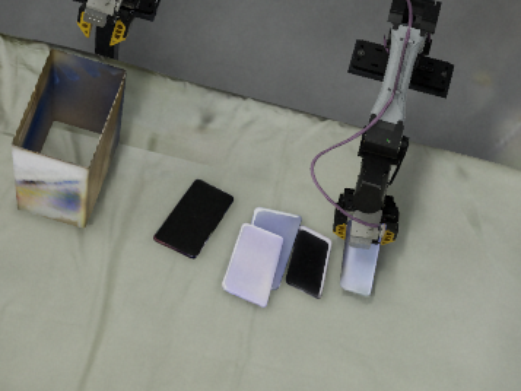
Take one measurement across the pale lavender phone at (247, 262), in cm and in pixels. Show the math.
True size: about 9.1 cm
Edges: (230, 257), (275, 272)
Apparent size = sqrt((275 - 230)^2 + (272 - 257)^2) = 47 px
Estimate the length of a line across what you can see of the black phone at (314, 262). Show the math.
True size: about 7.3 cm
Edges: (291, 257), (328, 266)
Apparent size = sqrt((328 - 291)^2 + (266 - 257)^2) = 38 px
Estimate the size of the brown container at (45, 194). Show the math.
True size: about 31.5 cm
Edges: (40, 215), (92, 60)
Apparent size = sqrt((92 - 40)^2 + (215 - 60)^2) = 163 px
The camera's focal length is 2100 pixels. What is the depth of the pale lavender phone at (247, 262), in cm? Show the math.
Distance from the camera = focal length * true size / apparent size = 2100 * 9.1 / 47 = 406.6 cm
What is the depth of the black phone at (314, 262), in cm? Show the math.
Distance from the camera = focal length * true size / apparent size = 2100 * 7.3 / 38 = 403.4 cm
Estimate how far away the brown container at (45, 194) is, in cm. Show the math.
Distance from the camera = focal length * true size / apparent size = 2100 * 31.5 / 163 = 405.8 cm
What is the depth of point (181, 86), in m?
4.242
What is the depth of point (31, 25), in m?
4.815
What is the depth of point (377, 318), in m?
4.056
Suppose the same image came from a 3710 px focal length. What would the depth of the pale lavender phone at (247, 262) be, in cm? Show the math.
Distance from the camera = focal length * true size / apparent size = 3710 * 9.1 / 47 = 718.3 cm
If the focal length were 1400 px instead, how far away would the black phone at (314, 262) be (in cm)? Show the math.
Distance from the camera = focal length * true size / apparent size = 1400 * 7.3 / 38 = 268.9 cm
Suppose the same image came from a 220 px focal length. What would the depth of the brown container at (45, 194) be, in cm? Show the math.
Distance from the camera = focal length * true size / apparent size = 220 * 31.5 / 163 = 42.5 cm
